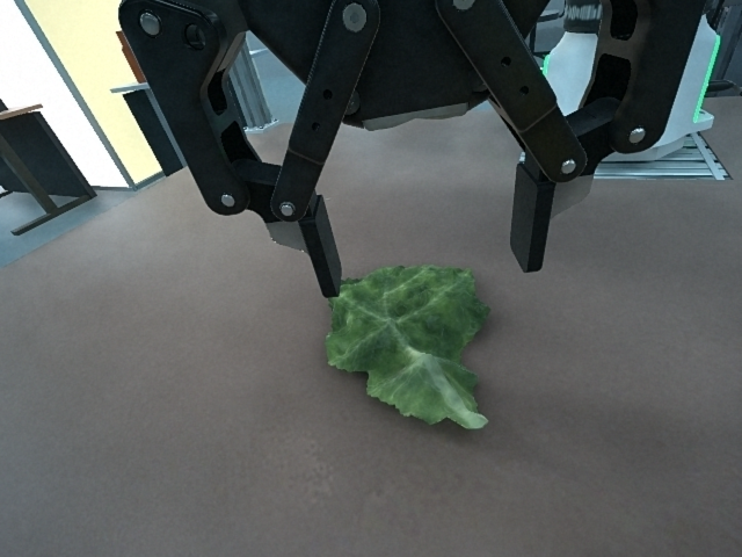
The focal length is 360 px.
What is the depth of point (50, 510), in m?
0.20
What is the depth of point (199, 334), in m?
0.30
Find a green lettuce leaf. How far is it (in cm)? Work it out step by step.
Pixel: (400, 303)
Endpoints: (324, 344), (464, 347)
Span in pixels = √((464 − 324)² + (347 − 344)²) = 140 px
Real span ≈ 9.3 cm
Distance = focal length × real span ÷ span in pixels = 360 × 9.3 ÷ 140 = 23.9 cm
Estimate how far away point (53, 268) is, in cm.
43.7
